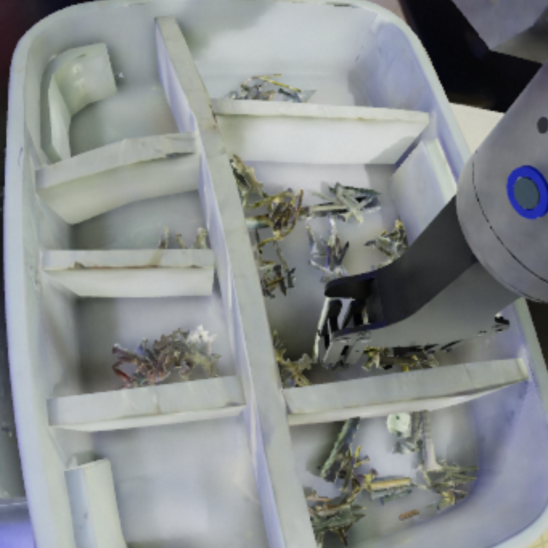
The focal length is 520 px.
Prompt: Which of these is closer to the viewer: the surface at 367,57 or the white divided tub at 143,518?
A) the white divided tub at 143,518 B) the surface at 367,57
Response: A) the white divided tub at 143,518

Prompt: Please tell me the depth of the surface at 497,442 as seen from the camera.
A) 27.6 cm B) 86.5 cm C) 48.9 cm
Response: A) 27.6 cm

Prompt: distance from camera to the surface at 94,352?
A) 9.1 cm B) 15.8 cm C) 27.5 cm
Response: C) 27.5 cm

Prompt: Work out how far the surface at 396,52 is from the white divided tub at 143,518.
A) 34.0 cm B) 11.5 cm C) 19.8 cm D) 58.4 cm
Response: A) 34.0 cm

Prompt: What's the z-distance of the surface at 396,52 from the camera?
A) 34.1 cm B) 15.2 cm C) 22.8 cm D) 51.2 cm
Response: A) 34.1 cm

